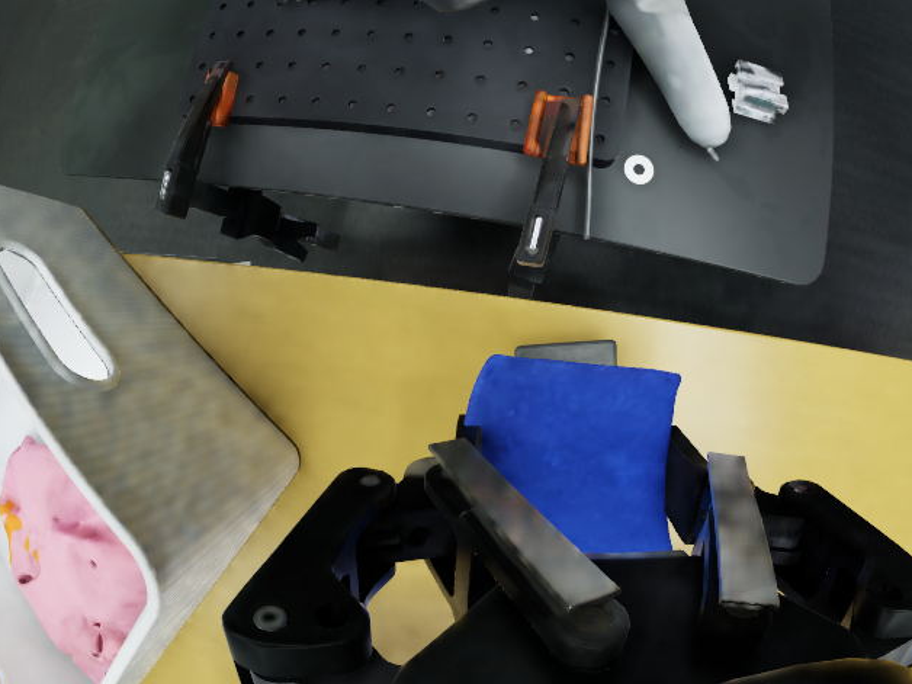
Q: Give me the in-plane correction for aiming the gripper at the thin grey metal rod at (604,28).
A: 4.6 cm to the right, 19.3 cm up.
Q: Along the approach direction, how far is the thin grey metal rod past the fingertips?
A: Approx. 15.3 cm.
